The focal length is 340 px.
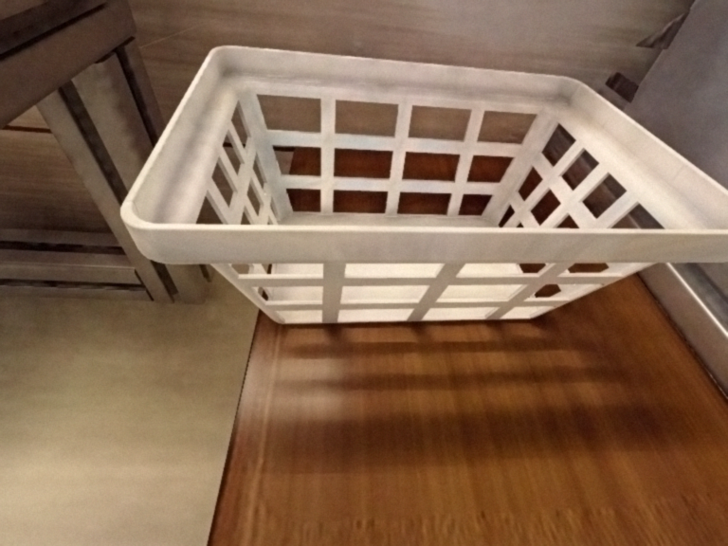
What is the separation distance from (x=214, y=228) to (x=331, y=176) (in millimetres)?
99

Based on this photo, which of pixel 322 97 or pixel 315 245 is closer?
pixel 315 245

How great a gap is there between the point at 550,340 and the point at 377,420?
76 mm

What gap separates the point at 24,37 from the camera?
123 millimetres

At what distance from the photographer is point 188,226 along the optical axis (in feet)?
0.211

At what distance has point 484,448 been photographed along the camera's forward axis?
0.343 feet

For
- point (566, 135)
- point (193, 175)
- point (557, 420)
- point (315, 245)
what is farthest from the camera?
point (566, 135)

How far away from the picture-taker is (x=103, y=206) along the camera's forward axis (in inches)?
8.05

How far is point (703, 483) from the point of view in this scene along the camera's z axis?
0.104 meters

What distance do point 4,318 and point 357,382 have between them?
1.005 feet

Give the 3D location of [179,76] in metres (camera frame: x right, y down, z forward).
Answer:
(-0.108, -0.115, 0.200)

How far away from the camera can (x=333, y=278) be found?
0.307ft

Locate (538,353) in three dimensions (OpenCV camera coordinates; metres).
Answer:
(0.066, 0.030, 0.129)

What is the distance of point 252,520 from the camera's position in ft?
0.287

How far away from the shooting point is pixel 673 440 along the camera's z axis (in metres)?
0.112

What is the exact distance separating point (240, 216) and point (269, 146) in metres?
0.048

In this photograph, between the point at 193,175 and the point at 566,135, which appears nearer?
the point at 193,175

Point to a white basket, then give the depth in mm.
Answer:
[373, 275], 96 mm
